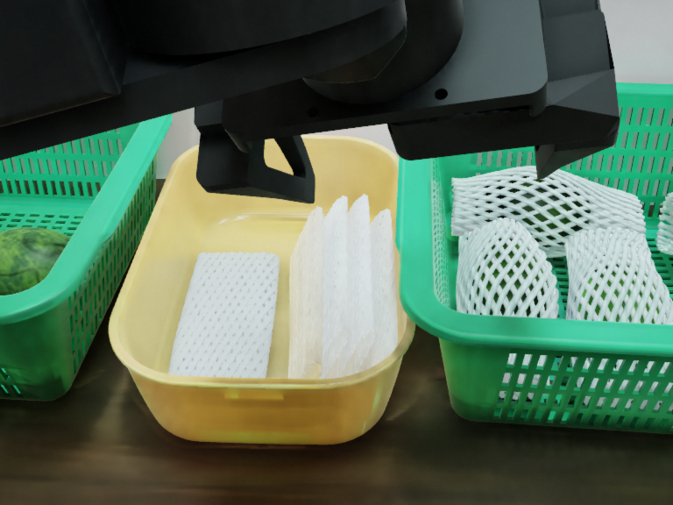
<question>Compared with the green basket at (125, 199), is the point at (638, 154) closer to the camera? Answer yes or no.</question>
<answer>No</answer>
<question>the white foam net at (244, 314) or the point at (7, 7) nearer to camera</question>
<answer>The point at (7, 7)</answer>
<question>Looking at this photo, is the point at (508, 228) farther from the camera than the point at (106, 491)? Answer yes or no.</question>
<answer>Yes</answer>
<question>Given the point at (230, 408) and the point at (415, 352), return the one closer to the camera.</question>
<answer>The point at (230, 408)</answer>
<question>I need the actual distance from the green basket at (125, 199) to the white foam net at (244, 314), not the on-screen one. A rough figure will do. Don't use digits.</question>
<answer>Eleven centimetres</answer>
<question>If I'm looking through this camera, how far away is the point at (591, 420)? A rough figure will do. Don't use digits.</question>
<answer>Forty-one centimetres</answer>
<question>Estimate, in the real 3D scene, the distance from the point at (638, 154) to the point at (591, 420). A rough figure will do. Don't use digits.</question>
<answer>Twenty-two centimetres</answer>
